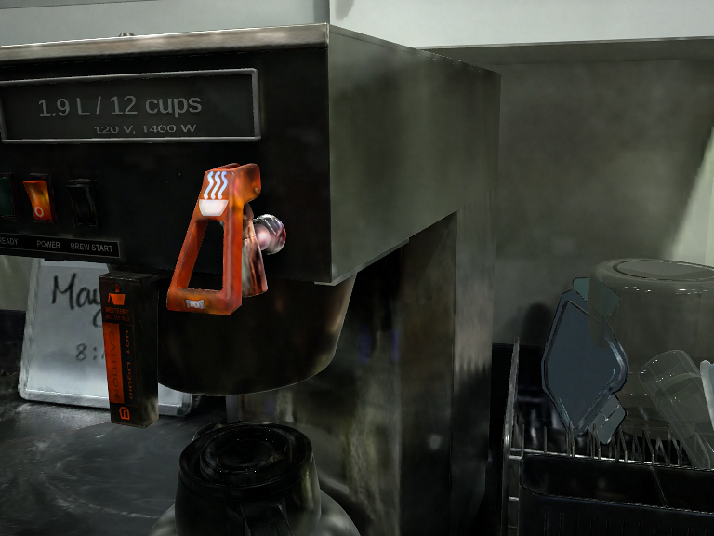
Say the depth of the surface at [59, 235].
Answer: 355 millimeters.
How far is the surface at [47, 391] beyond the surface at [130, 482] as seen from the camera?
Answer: 214 millimeters.
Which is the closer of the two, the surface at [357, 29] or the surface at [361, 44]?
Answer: The surface at [361, 44].
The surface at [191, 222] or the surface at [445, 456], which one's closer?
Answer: The surface at [191, 222].
